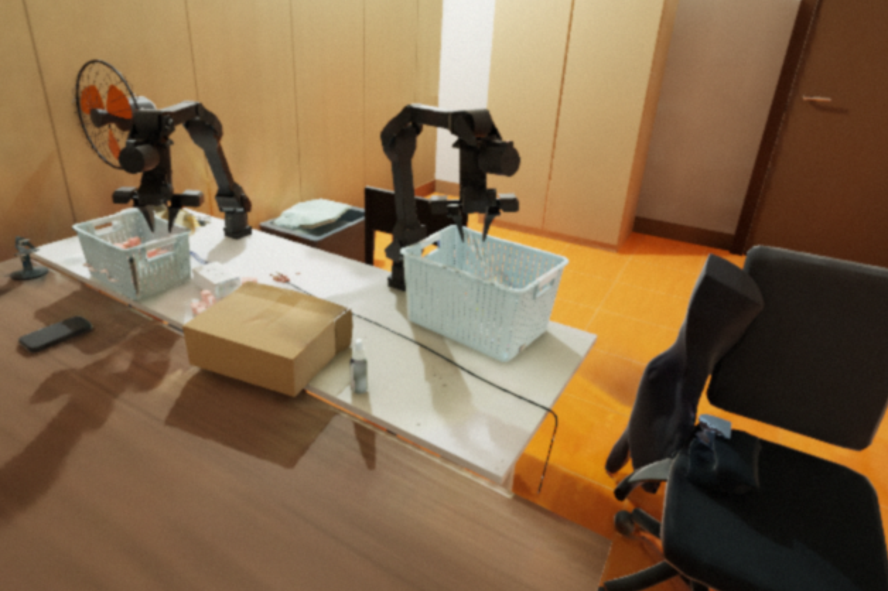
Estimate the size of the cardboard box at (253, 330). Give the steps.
Actual size ≈ 27.9 cm
Opposite edges: (199, 314), (335, 356)
Size in the image = √((335 - 199)² + (356 - 314)²) = 142 px
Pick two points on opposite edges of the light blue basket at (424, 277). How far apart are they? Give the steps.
Actual size ≈ 33.4 cm
Opposite edges: (404, 270), (551, 314)
Size in the image = √((551 - 404)² + (314 - 270)²) = 153 px
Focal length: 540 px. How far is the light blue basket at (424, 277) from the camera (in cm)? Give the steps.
Depth = focal length · actual size / size in the image = 540 · 33.4 / 153 = 117.9 cm
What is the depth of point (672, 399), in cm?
134.0
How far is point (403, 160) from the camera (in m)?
1.291
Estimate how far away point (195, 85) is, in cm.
246.0
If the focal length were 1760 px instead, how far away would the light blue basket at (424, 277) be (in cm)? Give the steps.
Depth = focal length · actual size / size in the image = 1760 · 33.4 / 153 = 384.2 cm
